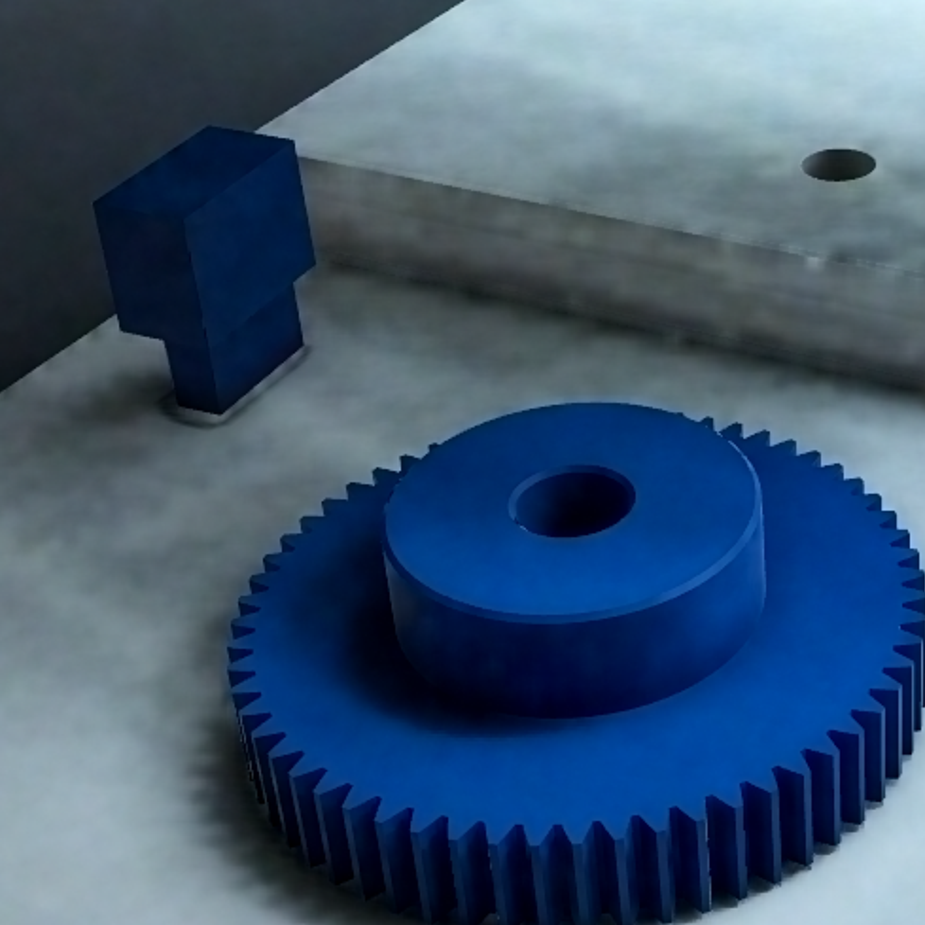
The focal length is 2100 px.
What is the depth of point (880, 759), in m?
0.177
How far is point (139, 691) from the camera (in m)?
0.196
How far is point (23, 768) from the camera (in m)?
0.187
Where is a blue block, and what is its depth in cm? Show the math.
Location: (176, 258)
Edges: (186, 140), (242, 396)
Apparent span = sqrt((242 - 186)^2 + (396 - 140)^2) = 262 px
Real span: about 3.0 cm
Depth = focal length * real span / apparent span = 2100 * 3.0 / 262 = 24.0 cm
